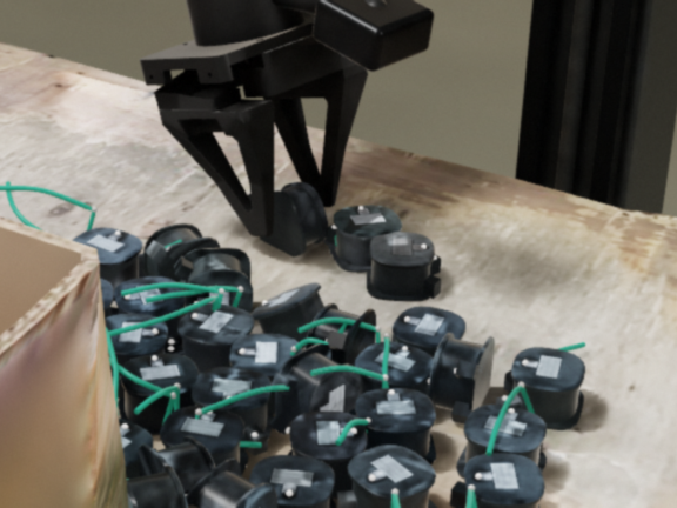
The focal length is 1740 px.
**Question:** Would the black component at (302, 209) be farther from the viewpoint than the spot at (26, 329)? (Y/N)
**Answer:** Y

**Question:** dist the black component at (302, 209) to the spot at (323, 442)?
**Answer:** About 7.8 inches apart.

**Question:** Estimate depth: the spot at (353, 373).
**Answer:** 30.3 inches from the camera.

**Question:** Give me the depth of the spot at (483, 393).
**Answer:** I'd say 31.3 inches.

**Question:** what is distance between the spot at (353, 373) and the spot at (535, 38)
**Answer:** Estimated: 26.6 inches.

**Question:** Distance, the spot at (178, 441) to the spot at (525, 118)?
**Answer:** ~29.8 inches

**Question:** I'm trying to tell which is farther from the camera, the spot at (323, 442) or the spot at (525, 118).
**Answer:** The spot at (525, 118) is the farther one.

